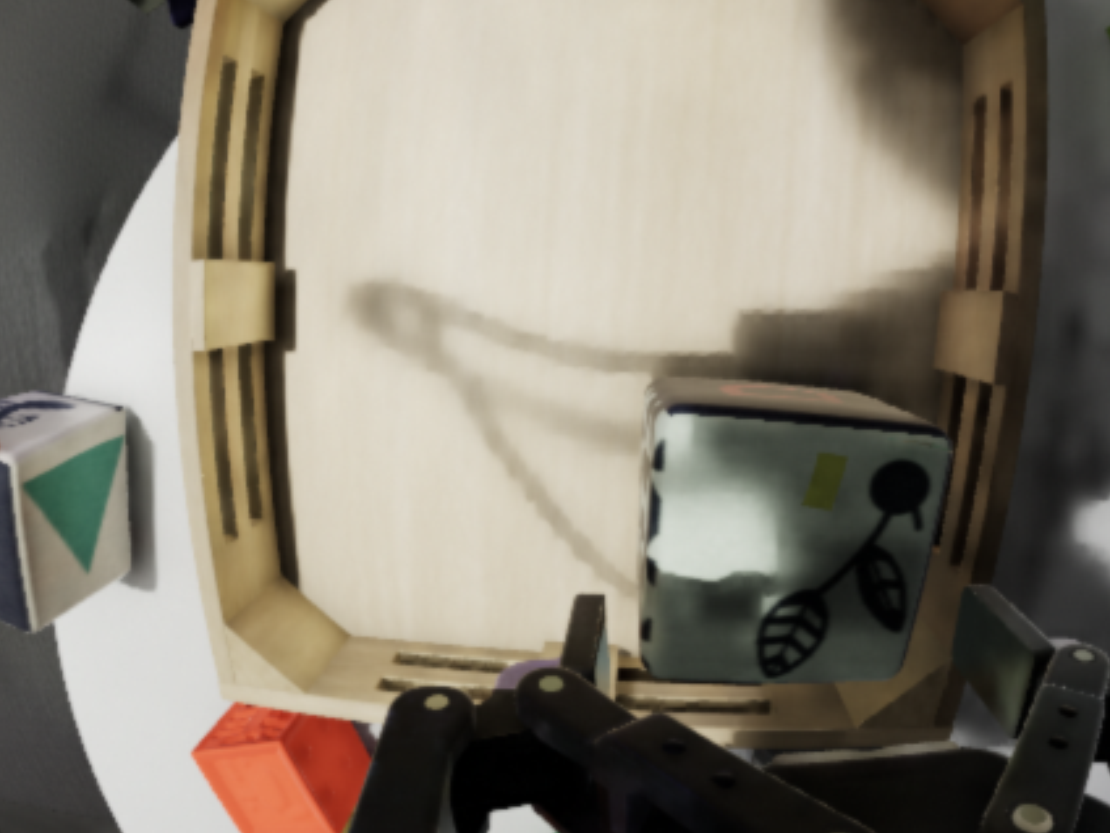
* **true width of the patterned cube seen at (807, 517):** 81 mm.
